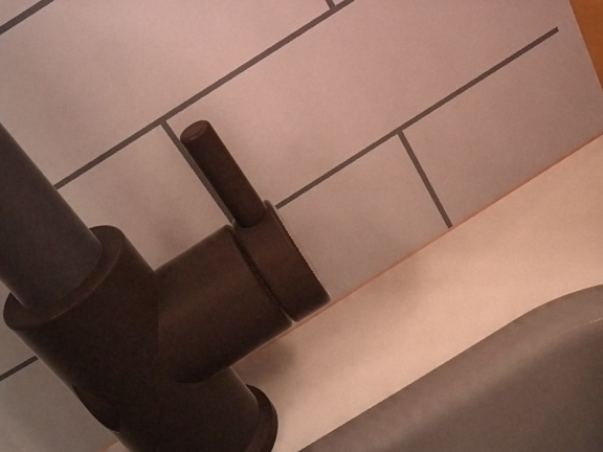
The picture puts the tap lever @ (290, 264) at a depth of 0.197 m.
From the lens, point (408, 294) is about 0.240 m away.
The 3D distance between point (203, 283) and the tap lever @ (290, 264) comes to 0.020 m.
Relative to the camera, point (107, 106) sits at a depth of 0.211 m.
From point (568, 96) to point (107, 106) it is 0.123 m.
